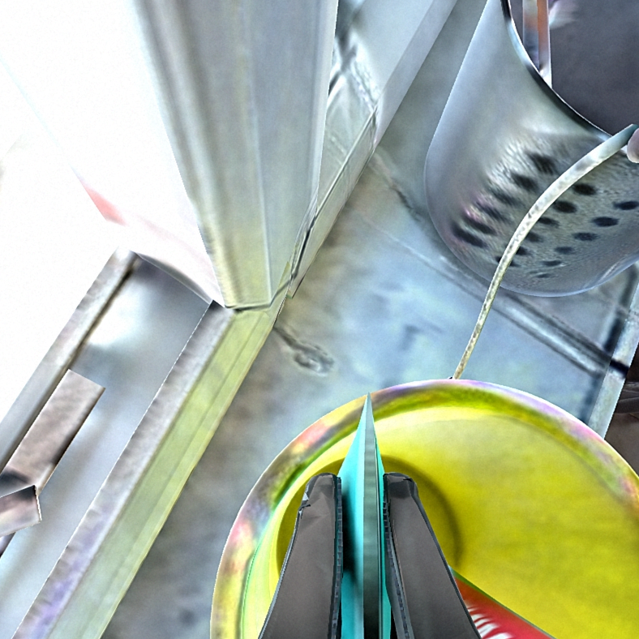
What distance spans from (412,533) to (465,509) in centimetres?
18.7

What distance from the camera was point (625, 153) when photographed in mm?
188

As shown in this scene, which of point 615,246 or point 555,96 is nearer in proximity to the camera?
point 555,96

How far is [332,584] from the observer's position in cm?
8.3

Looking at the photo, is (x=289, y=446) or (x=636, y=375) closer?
(x=289, y=446)

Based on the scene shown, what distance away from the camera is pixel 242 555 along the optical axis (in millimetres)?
149

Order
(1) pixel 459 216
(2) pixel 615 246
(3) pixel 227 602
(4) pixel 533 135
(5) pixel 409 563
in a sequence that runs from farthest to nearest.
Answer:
(1) pixel 459 216 → (2) pixel 615 246 → (4) pixel 533 135 → (3) pixel 227 602 → (5) pixel 409 563

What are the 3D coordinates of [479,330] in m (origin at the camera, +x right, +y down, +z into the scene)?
(0.063, 0.004, 0.254)

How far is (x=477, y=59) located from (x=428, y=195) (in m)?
0.09

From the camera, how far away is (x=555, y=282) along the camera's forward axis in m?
0.29

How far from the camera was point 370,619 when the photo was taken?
0.283 feet

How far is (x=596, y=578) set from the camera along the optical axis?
0.18 meters

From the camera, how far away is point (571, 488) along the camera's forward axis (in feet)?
0.58

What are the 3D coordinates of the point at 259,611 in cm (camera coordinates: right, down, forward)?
(-1.7, 8.2, 18.8)

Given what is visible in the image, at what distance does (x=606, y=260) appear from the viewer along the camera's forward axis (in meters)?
0.26

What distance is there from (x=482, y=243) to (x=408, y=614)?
0.739ft

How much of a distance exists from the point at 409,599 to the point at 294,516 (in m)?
0.21

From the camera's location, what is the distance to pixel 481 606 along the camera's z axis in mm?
183

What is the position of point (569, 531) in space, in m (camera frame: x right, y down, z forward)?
(0.073, 0.061, 0.190)

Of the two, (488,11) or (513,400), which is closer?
(513,400)

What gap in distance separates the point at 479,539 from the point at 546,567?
0.05 metres

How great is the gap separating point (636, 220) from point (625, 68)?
120 mm

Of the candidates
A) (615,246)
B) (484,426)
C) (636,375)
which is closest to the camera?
(484,426)
